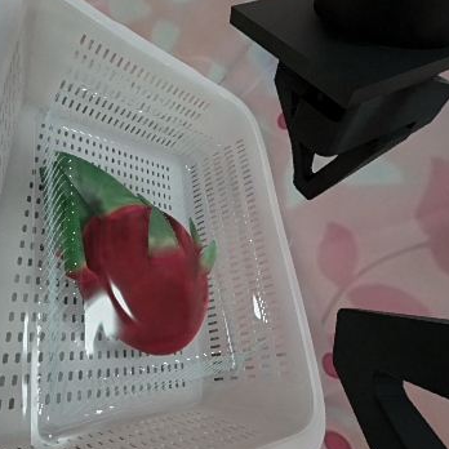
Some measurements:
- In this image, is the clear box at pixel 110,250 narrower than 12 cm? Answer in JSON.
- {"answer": false}
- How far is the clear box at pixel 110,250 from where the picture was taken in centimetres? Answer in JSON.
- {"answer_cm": 15.6}
